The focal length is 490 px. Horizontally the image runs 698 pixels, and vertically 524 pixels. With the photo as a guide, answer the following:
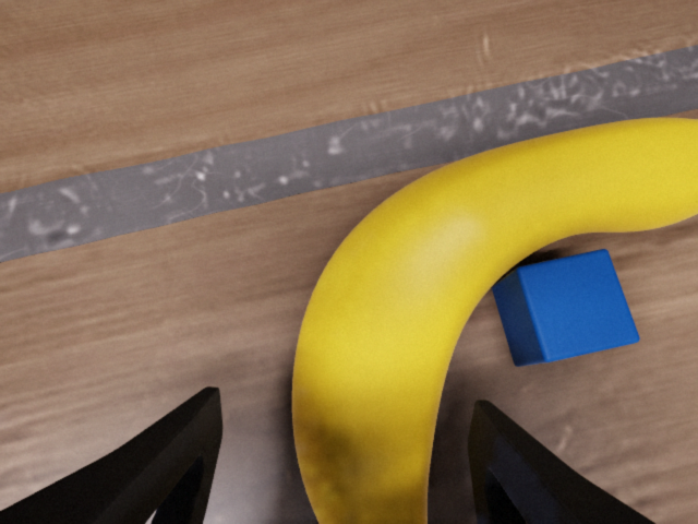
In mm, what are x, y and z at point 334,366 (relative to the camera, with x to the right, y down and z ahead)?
(-4, 25, 117)

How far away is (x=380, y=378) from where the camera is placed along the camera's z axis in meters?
0.12

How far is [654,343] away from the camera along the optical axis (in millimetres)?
148

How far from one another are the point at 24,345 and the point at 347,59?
0.14 m

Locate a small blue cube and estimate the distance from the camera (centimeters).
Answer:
(552,322), 12.4 centimeters

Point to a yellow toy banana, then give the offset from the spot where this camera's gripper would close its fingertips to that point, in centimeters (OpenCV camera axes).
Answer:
(506, 204), offset (4.0, -5.0, 0.8)

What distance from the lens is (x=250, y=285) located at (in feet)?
0.50

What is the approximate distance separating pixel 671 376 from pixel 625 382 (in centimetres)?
1.4

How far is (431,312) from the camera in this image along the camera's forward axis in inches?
4.80

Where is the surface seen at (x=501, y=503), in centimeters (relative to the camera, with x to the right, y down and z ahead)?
(3.0, 4.8, 9.8)

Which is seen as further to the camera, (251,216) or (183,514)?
(251,216)

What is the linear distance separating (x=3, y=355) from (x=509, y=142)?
0.17m

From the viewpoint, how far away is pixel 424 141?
6.50 inches

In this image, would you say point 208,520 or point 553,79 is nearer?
point 208,520

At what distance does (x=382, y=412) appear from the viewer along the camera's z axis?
11.2 centimetres

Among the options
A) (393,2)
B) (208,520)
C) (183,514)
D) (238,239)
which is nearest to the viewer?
(183,514)

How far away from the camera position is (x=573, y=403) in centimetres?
14.4

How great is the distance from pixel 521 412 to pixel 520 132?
0.09 metres

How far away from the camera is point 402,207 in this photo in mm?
127
